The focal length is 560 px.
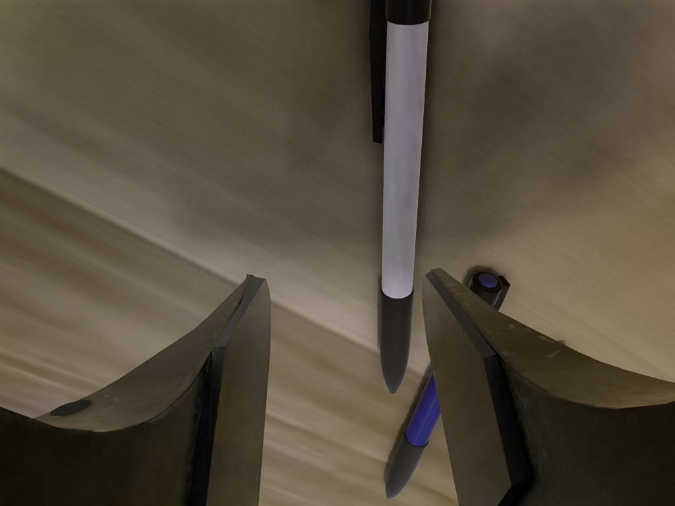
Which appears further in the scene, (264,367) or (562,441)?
(264,367)

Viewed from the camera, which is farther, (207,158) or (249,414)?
(207,158)

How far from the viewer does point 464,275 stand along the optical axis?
18.2 centimetres

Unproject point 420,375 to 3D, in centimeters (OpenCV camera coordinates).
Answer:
(3.2, 4.8, 21.7)

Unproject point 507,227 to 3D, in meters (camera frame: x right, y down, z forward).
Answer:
(0.052, -0.008, 0.169)

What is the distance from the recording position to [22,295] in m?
0.20

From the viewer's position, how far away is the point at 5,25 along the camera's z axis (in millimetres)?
134

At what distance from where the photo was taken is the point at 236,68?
139mm

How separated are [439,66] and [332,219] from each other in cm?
5.4

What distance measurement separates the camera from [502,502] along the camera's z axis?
89 millimetres

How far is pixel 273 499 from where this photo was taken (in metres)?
0.29

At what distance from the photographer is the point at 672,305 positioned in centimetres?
18.8

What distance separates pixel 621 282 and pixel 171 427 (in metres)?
0.16

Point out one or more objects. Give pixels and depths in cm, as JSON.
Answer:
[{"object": "white pen", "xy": [404, 102], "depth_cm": 13.3}, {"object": "blue pen", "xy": [418, 432], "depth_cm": 22.5}]

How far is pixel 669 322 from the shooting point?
194mm

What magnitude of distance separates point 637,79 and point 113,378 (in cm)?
20.8

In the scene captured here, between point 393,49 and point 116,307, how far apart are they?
0.13 meters

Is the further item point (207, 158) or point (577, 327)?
point (577, 327)
